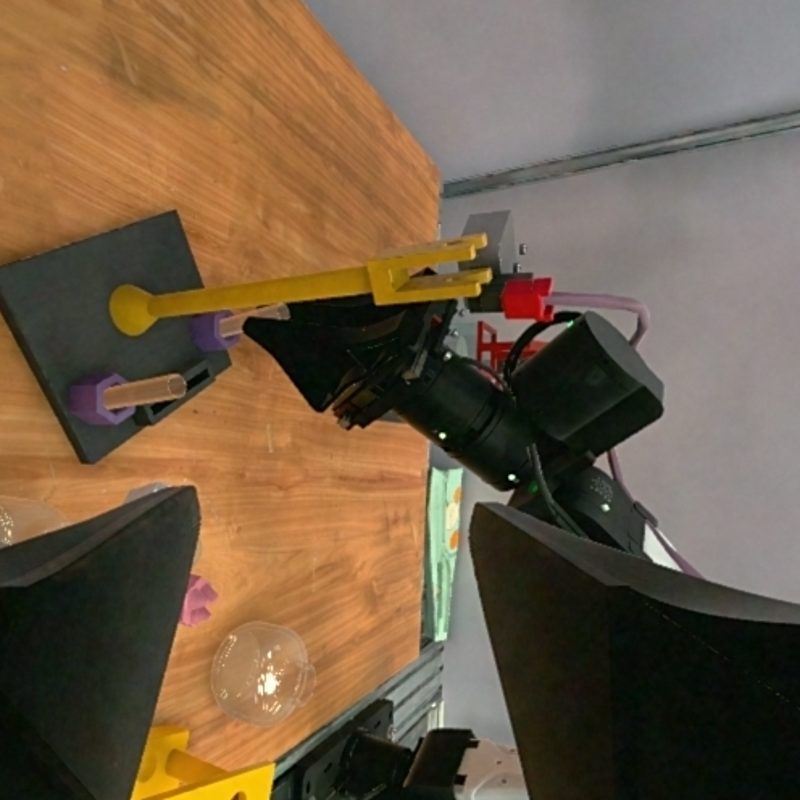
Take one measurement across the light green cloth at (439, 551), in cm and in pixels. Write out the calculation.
Physical size: about 25.8 cm
Edge pixels: (434, 641), (444, 471)
Apparent size = sqrt((444 - 434)^2 + (641 - 471)^2) = 170 px
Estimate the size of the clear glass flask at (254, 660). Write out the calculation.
Physical size: about 7.9 cm
Edge pixels: (239, 625), (281, 722)
Apparent size = sqrt((281 - 239)^2 + (722 - 625)^2) = 106 px
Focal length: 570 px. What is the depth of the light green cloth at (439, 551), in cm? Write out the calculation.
Depth = focal length * physical size / apparent size = 570 * 25.8 / 170 = 86.5 cm
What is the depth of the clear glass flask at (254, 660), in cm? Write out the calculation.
Depth = focal length * physical size / apparent size = 570 * 7.9 / 106 = 42.5 cm
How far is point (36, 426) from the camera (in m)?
0.323
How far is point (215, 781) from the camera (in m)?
0.319
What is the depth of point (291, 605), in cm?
54.0
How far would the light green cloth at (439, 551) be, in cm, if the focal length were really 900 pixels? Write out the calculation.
Depth = focal length * physical size / apparent size = 900 * 25.8 / 170 = 136.6 cm
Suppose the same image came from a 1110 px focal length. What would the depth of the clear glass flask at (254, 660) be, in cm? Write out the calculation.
Depth = focal length * physical size / apparent size = 1110 * 7.9 / 106 = 82.7 cm
